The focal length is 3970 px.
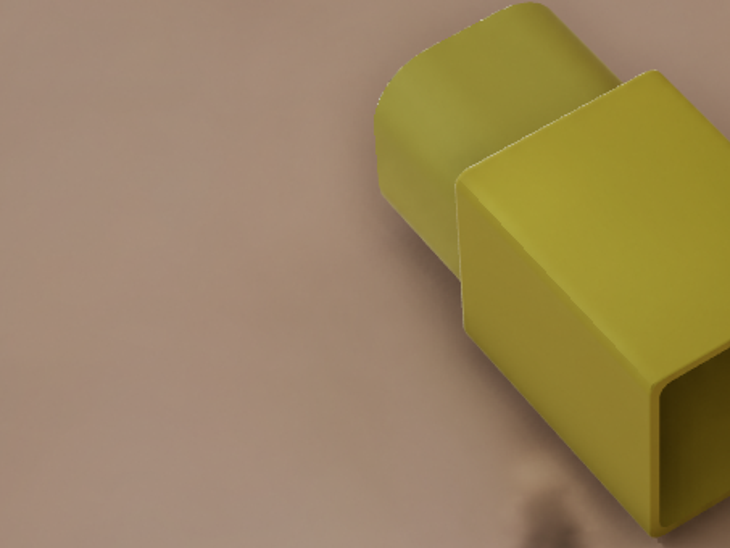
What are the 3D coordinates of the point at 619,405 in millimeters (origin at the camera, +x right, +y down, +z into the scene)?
(30, 16, 469)

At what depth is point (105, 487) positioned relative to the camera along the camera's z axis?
0.49 m

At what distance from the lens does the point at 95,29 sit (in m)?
0.54

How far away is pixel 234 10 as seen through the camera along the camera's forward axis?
54.4cm

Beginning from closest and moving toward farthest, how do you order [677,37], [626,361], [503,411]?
[626,361]
[503,411]
[677,37]

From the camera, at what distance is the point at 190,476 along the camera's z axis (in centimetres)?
49.3

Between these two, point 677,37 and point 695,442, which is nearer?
point 695,442

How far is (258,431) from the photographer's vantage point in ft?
1.63

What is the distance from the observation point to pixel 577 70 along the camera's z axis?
49.2 centimetres

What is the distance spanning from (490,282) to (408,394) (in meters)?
0.02

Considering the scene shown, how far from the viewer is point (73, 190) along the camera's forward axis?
52.4cm

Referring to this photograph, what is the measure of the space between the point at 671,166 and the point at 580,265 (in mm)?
19

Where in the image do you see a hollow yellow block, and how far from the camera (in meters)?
[611, 261], 0.470 meters

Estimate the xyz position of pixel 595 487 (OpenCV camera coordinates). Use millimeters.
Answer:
(28, 26, 488)

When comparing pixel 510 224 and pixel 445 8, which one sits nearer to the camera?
pixel 510 224

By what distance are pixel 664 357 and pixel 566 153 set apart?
0.111 ft

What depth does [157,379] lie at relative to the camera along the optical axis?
503 mm
